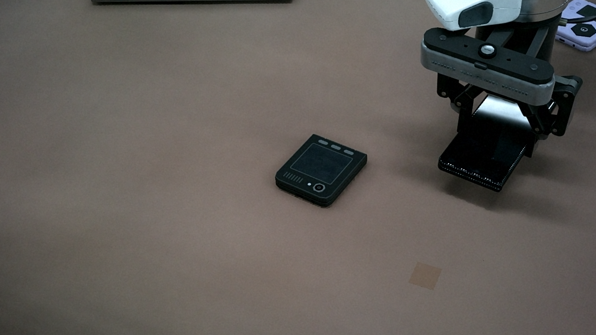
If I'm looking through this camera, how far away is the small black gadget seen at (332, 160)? By my estimate, the small black gadget seen at (332, 160) is 87.9cm from the camera.
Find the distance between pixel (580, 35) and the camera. The estimated depth of pixel (580, 35) from the camera is 101.7cm.
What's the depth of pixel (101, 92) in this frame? Seen from the camera, pixel (101, 92) lies at a depth of 102.6cm.
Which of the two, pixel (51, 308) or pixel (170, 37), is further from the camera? Measured from the camera, the farther of pixel (51, 308) and pixel (170, 37) is pixel (170, 37).
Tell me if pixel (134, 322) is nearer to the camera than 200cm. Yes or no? yes
